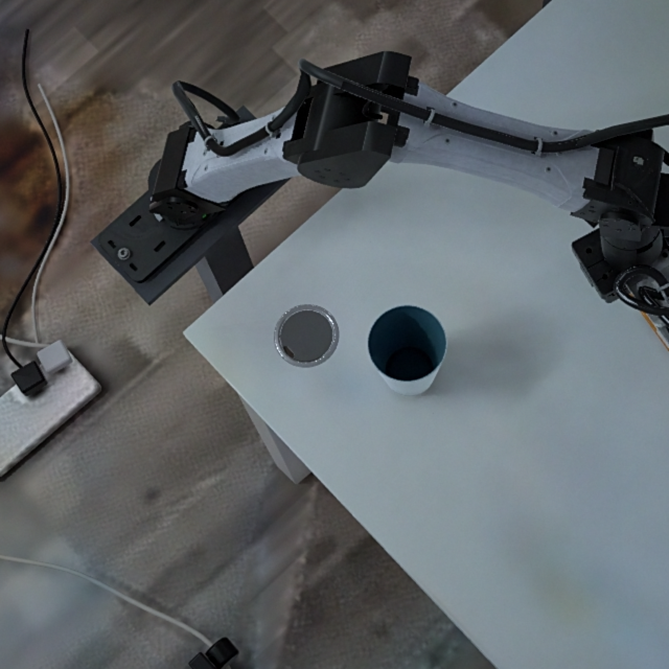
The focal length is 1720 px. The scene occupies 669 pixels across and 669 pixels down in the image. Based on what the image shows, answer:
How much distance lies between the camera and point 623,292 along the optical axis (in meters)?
1.611

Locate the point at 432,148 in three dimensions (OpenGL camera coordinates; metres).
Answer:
(0.082, 0.156, -1.443)

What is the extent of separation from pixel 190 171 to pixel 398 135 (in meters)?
0.306

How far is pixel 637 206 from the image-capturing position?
1.469m

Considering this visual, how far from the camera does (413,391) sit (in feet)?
5.744

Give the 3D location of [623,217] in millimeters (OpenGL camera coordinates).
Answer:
(248, 100, -1476)

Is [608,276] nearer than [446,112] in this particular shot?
No

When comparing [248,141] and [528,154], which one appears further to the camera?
[248,141]

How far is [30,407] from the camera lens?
2.557 meters

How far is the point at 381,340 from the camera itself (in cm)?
173.7

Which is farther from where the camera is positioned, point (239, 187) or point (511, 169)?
point (239, 187)

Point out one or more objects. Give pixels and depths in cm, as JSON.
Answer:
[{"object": "cup", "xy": [413, 348], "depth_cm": 180.1}, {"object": "white power strip", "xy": [33, 408], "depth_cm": 255.7}]

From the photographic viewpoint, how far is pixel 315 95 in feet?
4.953

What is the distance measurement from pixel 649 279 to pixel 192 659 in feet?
3.473

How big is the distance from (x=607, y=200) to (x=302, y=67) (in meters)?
0.282

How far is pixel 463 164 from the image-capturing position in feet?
4.812

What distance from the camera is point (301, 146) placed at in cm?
150.1

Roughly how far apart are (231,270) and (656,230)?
61.2cm
